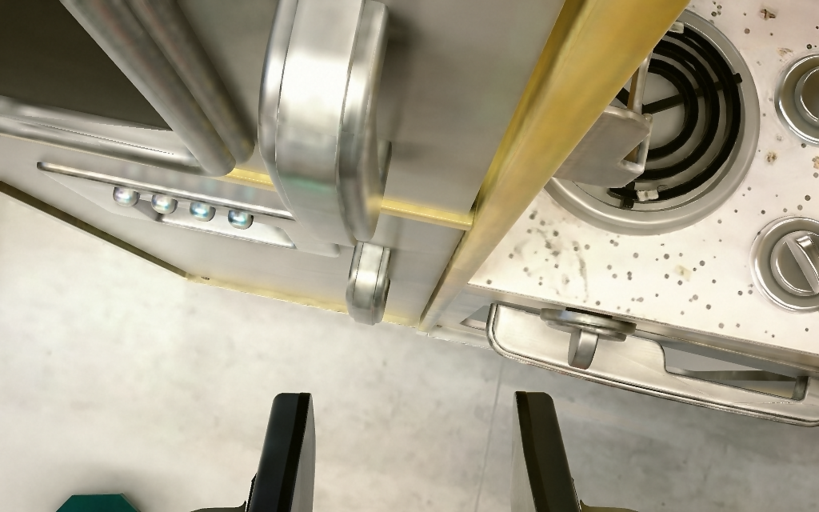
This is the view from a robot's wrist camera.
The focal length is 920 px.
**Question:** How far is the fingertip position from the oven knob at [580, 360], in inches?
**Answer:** Distance is 15.3 inches.

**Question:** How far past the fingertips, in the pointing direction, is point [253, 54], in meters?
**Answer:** Roughly 0.057 meters ahead of the tips.

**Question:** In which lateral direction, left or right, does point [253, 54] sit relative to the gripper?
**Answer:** Easy: left.

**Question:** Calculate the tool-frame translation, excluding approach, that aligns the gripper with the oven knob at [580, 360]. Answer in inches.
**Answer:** You'd move 3.9 inches right and 7.7 inches down.

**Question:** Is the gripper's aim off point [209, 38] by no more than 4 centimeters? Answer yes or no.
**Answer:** No

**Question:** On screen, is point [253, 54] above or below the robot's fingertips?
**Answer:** In the photo, point [253, 54] is above the robot's fingertips.

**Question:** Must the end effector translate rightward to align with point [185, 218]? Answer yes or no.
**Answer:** No

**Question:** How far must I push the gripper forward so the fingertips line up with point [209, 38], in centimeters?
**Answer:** 5.4 centimeters ahead.

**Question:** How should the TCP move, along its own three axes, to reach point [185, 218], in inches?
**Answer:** It's 5.1 inches left, 4.6 inches down and 13.8 inches forward.

